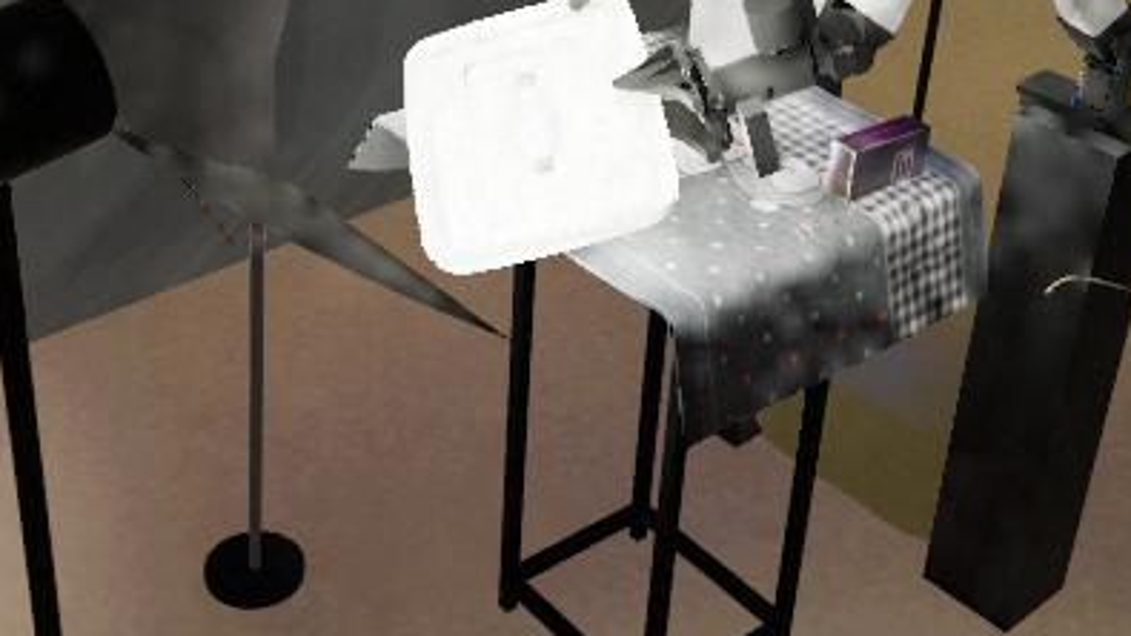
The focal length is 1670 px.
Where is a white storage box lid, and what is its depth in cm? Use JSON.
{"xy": [548, 121], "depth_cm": 183.1}
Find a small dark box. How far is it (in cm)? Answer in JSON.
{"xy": [854, 153], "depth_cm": 178.0}
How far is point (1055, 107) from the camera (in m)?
2.032
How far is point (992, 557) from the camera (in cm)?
226.4
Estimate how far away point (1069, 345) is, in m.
2.067
